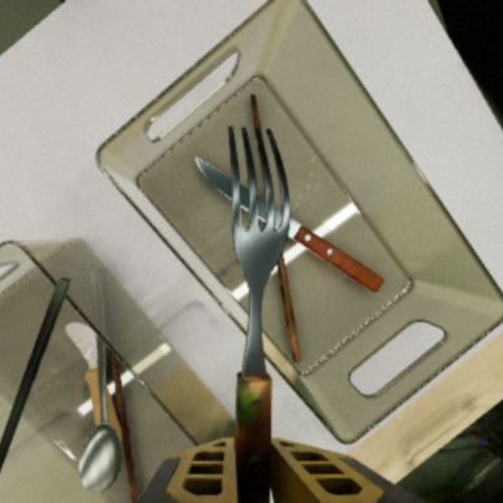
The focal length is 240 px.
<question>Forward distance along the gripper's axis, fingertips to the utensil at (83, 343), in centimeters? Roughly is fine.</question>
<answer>11 centimeters</answer>
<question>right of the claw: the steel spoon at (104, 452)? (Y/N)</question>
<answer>N</answer>
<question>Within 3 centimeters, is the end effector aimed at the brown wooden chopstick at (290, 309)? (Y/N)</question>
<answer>N</answer>
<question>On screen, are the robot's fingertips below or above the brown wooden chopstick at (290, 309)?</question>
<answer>below</answer>
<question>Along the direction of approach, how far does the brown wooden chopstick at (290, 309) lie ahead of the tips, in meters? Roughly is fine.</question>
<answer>0.11 meters</answer>
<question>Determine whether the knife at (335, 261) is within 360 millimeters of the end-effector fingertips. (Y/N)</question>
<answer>Y</answer>
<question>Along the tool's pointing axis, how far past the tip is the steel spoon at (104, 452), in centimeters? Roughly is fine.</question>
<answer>11 centimeters</answer>
